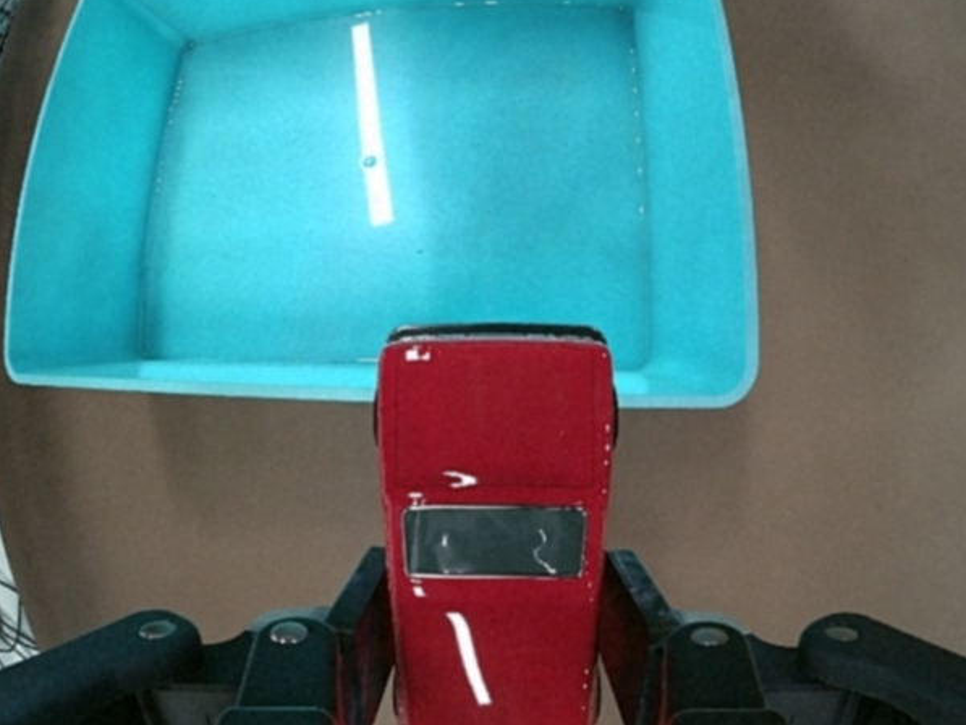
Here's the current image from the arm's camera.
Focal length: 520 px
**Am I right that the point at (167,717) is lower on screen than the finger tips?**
Yes.

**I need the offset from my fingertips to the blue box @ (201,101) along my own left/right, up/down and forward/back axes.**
Left: 190 mm, up: 213 mm, forward: 162 mm.

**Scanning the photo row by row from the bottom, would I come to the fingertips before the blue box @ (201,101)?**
Yes.

